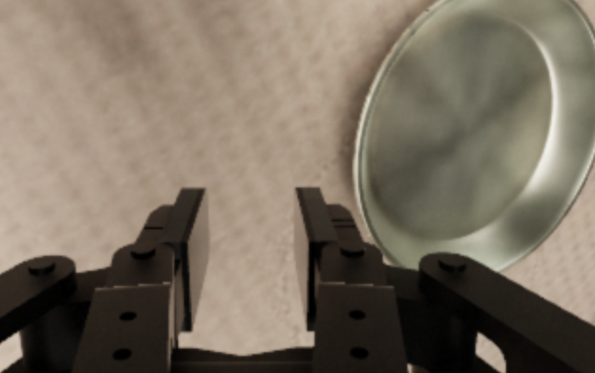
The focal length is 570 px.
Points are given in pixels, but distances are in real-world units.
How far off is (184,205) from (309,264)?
36mm

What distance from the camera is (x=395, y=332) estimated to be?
3.22 inches

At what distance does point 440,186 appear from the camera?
0.890 feet

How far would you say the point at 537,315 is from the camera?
9.6 centimetres

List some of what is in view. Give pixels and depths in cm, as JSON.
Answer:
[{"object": "silver metal plate", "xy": [512, 159], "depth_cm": 28.7}]

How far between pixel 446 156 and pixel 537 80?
0.06 meters

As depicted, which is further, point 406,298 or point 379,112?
point 379,112

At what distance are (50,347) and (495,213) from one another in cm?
23.9

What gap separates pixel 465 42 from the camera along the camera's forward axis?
0.822 ft

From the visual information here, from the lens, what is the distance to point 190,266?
0.12 metres

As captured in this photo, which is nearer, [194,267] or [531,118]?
[194,267]

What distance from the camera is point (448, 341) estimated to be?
11.0 cm

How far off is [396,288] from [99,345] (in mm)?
58

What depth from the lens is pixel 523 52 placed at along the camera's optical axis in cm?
26.8

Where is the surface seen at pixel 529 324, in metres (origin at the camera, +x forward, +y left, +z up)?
(0.094, -0.036, -0.021)

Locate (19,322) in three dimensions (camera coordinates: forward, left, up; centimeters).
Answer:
(9.5, 4.7, -2.3)

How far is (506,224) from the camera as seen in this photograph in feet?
0.97

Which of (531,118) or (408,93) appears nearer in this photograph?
(408,93)
